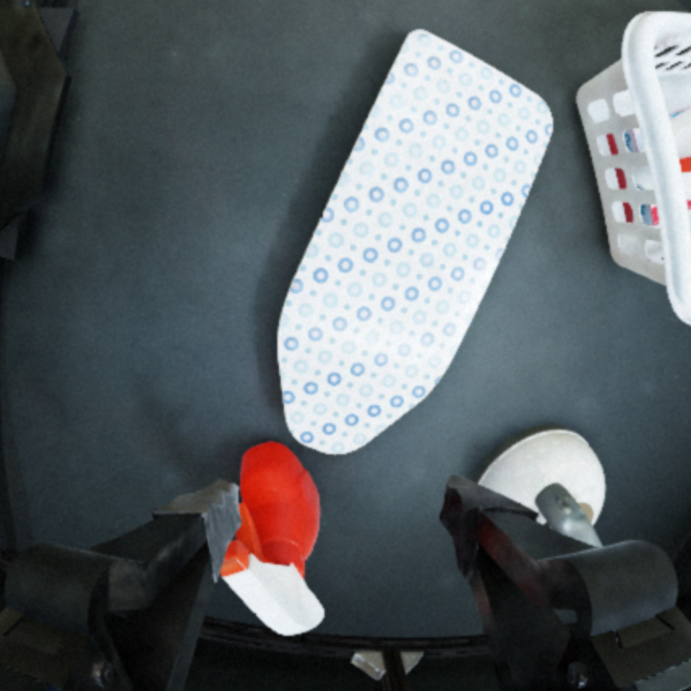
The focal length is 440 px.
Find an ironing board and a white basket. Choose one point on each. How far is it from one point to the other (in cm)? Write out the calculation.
Ironing board: pixel (412, 167), depth ≈ 25.9 cm
White basket: pixel (652, 88), depth ≈ 18.5 cm
Gap in the image plane ≈ 13.2 cm
Depth gap = 25.9 - 18.5 = 7.4 cm
Distance = sqrt(gap in the image plane^2 + depth gap^2) = sqrt(13.2^2 + 7.4^2) = 15.1 cm
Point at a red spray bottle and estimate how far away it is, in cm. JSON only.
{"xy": [270, 502], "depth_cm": 26.3}
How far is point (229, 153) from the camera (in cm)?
28.3
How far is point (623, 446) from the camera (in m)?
0.353
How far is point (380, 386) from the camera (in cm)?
28.2
